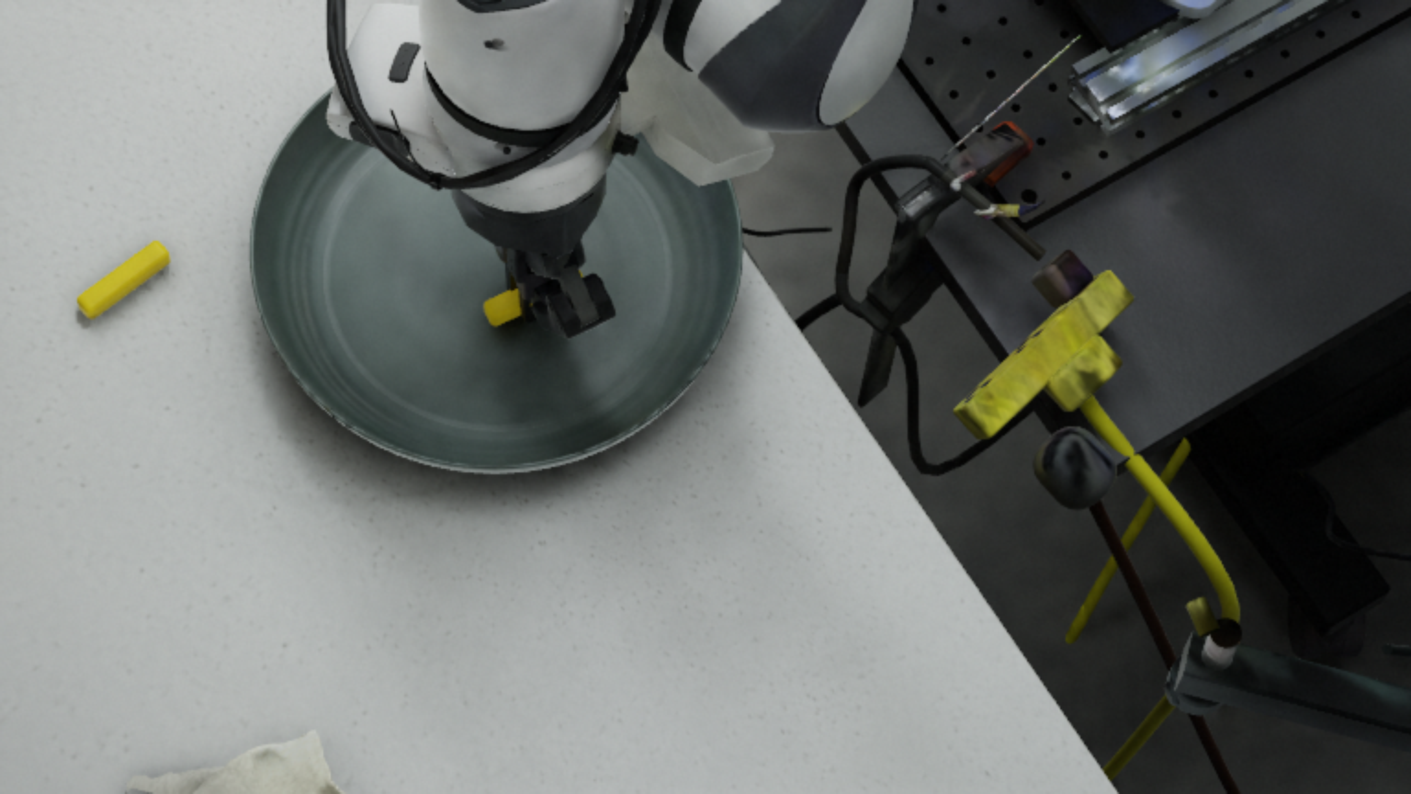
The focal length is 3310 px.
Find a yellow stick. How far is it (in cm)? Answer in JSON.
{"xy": [125, 276], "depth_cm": 168.1}
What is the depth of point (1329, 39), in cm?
187.7
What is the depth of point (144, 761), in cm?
158.9
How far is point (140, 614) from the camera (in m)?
1.62
